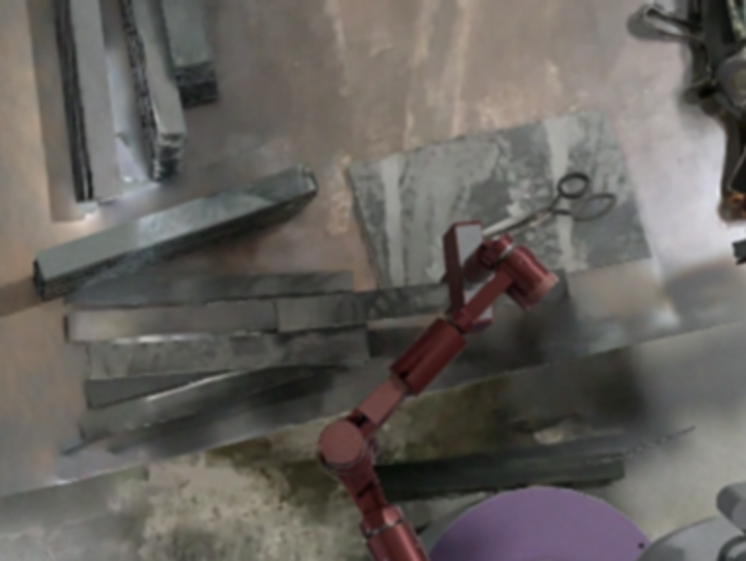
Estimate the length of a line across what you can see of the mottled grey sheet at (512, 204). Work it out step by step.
Actual size ≈ 49.2 cm
Opposite edges: (365, 235), (628, 180)
Apparent size = √((628 - 365)² + (235 - 180)²) = 269 px
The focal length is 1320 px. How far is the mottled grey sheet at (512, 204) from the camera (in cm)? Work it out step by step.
Distance = focal length × actual size / apparent size = 1320 × 49.2 / 269 = 241.4 cm
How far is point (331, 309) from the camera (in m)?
2.207
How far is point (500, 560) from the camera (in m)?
2.671
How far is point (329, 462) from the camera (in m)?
1.890
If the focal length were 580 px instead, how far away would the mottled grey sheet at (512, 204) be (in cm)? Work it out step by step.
Distance = focal length × actual size / apparent size = 580 × 49.2 / 269 = 106.1 cm
